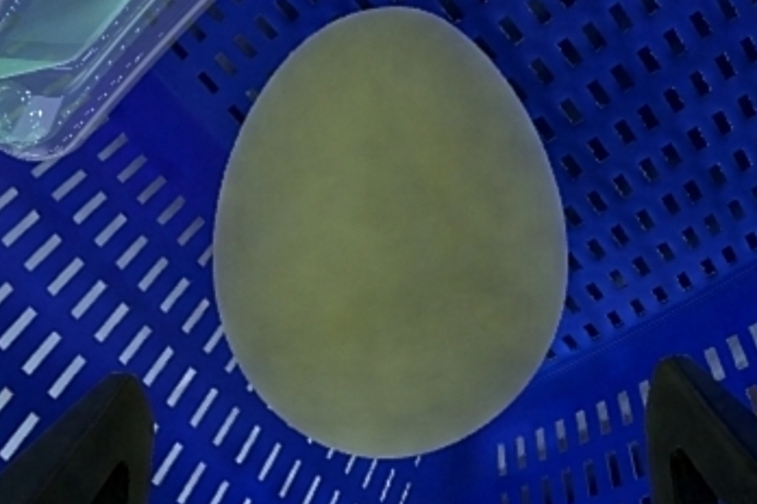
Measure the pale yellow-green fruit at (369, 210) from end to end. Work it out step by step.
Real size: about 7.2 cm
Edge pixels: (291, 54), (478, 428)
Size in pixels = sqrt((478 - 291)^2 + (428 - 54)^2) = 418 px
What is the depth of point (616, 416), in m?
0.162
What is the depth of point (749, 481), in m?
0.065
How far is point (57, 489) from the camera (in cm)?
6.8
